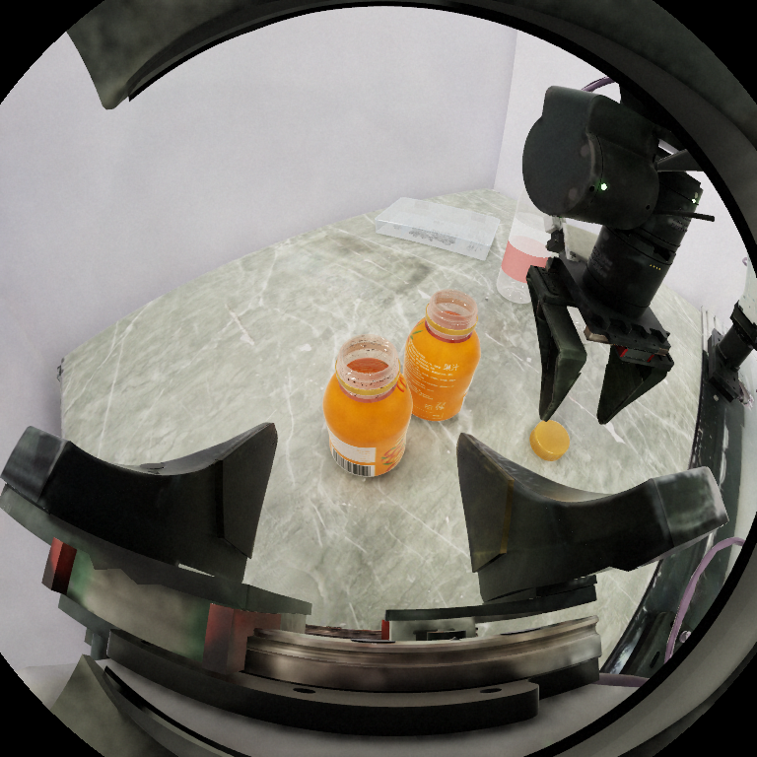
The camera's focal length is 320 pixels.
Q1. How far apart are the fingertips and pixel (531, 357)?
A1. Pixel (531, 357) is 28.9 cm away.

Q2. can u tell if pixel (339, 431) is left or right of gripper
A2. It's left for pixel (339, 431).

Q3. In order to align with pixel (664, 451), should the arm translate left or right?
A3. Going by the photo, right.

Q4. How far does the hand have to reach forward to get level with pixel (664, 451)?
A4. Looks like 5.0 cm.

